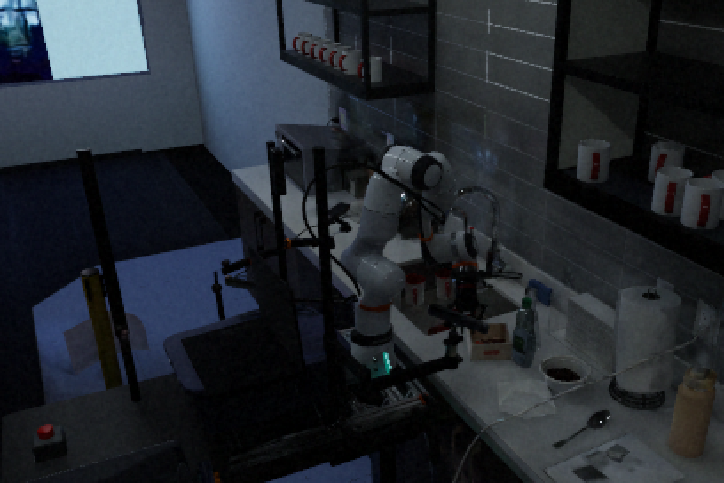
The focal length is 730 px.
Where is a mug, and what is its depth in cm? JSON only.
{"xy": [694, 215], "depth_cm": 164.8}
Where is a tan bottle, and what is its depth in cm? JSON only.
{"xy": [694, 421], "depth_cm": 188.2}
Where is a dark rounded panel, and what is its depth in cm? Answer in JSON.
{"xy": [187, 372], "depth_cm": 199.4}
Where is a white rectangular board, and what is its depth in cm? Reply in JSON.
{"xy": [623, 462], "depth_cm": 191.2}
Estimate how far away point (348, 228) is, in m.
2.546
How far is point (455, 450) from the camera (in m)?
2.307
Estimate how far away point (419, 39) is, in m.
3.161
